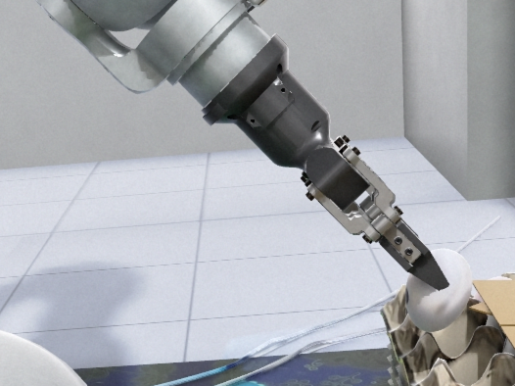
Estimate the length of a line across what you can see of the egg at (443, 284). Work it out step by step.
Actual size ≈ 5.4 cm
Opposite edges: (411, 319), (466, 261)
Apparent size = √((466 − 411)² + (319 − 261)²) = 80 px
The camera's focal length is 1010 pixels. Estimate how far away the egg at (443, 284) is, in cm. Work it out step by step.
Depth = focal length × actual size / apparent size = 1010 × 5.4 / 80 = 68.2 cm
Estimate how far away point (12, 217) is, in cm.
223.8
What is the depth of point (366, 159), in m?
2.53
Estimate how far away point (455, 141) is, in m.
2.10
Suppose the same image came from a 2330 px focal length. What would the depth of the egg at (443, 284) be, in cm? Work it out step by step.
Depth = focal length × actual size / apparent size = 2330 × 5.4 / 80 = 157.3 cm
